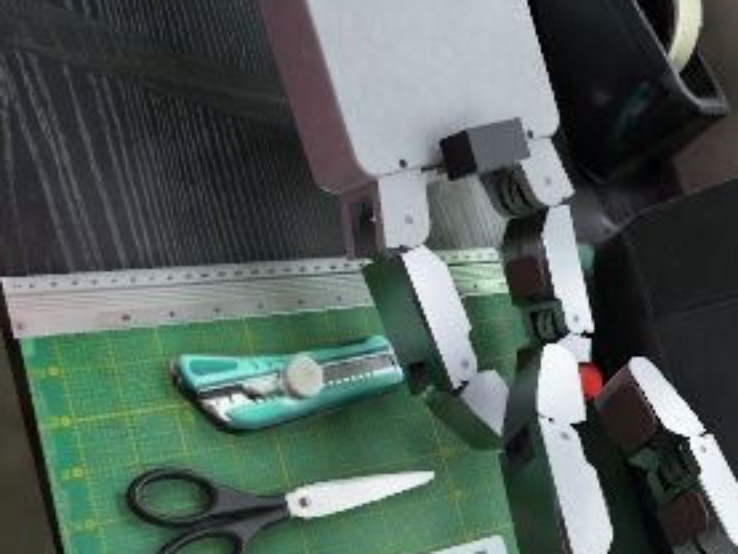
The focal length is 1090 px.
Find the depth of the black tape dispenser at (638, 131). Give it in cm. Round it.
=> 74
Guess how far the silver ruler at (57, 307) is from the lens. Give it in cm. Round it.
=> 54
I'd like the distance from the camera to the green cutting mat at (110, 398). Give it in cm. Round it.
=> 54
Can you tell if the black handled scissors at (219, 499) is closer to the camera than the surface at (710, 371)? (Y/N)
=> Y
I want to know how far the black handled scissors at (219, 499) is from the surface at (419, 544). Give it in cm. Round it.
=> 12
Tell me how far it is between the black tape dispenser at (638, 131) and the surface at (710, 371). Give it in cm. Round it.
=> 19
Between the surface at (158, 347) and the surface at (683, 230), which is nearer the lens?
=> surface at (158, 347)
Less than 30 centimeters from the camera: is that where the teal utility knife at (254, 384) is? (Y/N)
=> N
